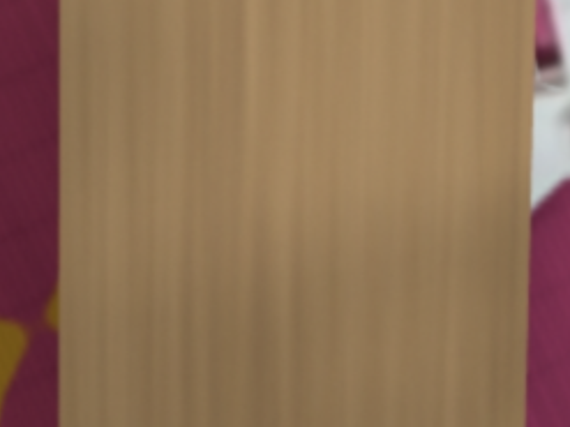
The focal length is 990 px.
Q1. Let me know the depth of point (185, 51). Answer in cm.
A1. 16.0 centimetres

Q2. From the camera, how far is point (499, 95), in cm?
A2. 16.0 centimetres

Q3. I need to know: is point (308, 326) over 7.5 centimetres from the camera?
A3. yes

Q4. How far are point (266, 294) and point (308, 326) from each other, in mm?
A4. 9 millimetres

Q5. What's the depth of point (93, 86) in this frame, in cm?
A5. 16.0 centimetres

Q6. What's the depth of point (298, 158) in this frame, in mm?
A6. 161 millimetres

